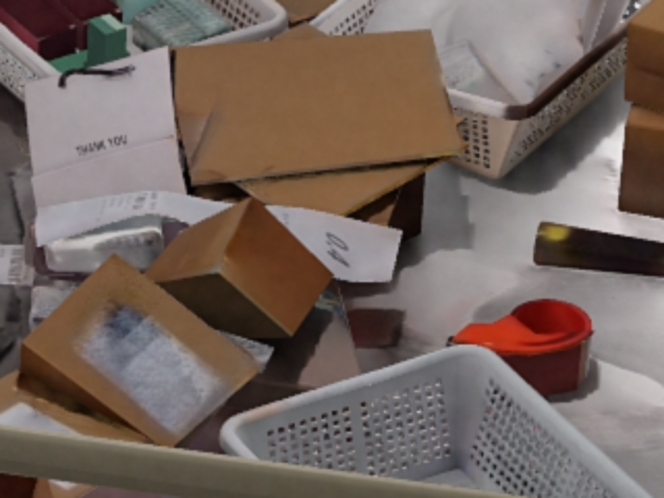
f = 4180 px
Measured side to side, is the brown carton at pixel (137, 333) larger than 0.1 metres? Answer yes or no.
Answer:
Yes.
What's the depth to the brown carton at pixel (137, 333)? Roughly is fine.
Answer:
4.1 metres.
